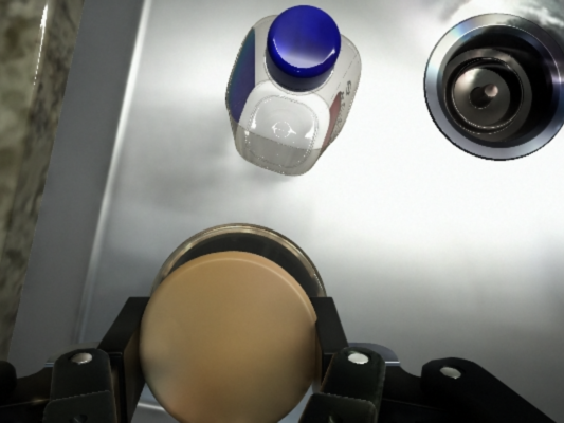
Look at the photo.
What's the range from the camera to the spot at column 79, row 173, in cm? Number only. 33.0
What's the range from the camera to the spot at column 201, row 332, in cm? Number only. 13.8
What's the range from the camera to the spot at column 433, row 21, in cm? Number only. 40.5
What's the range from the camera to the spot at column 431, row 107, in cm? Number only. 40.0
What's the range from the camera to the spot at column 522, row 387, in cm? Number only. 39.1
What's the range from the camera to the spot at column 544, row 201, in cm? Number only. 40.2
